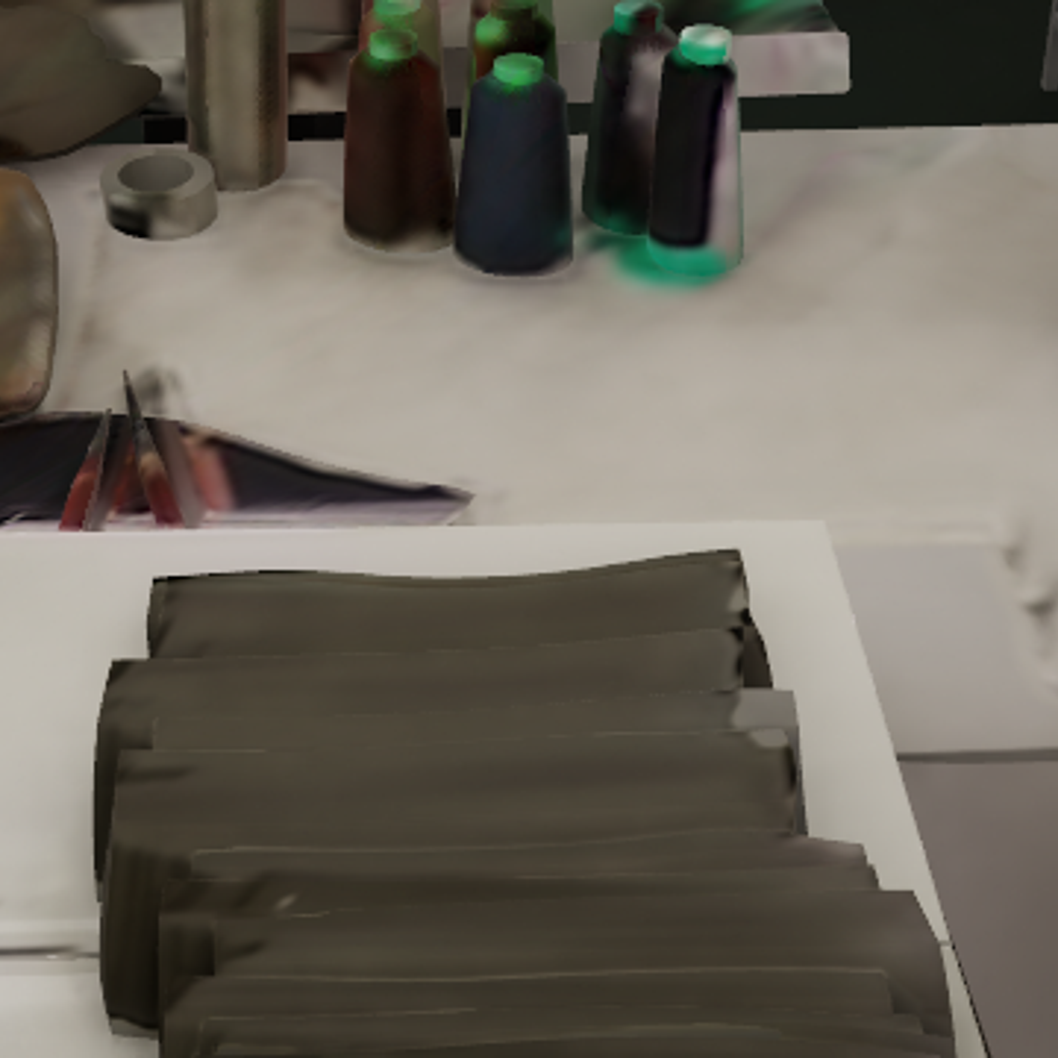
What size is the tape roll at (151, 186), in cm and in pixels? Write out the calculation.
Actual size ≈ 6.2 cm
Edges: (103, 204), (214, 185)
Size in the image = √((214 - 103)² + (204 - 185)²) = 113 px
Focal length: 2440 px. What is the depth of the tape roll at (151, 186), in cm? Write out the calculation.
Depth = focal length · actual size / size in the image = 2440 · 6.2 / 113 = 133.9 cm
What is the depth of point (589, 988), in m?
0.70
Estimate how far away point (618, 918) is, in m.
0.72
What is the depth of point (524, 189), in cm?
126.1
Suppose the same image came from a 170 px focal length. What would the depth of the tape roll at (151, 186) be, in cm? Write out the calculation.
Depth = focal length · actual size / size in the image = 170 · 6.2 / 113 = 9.3 cm
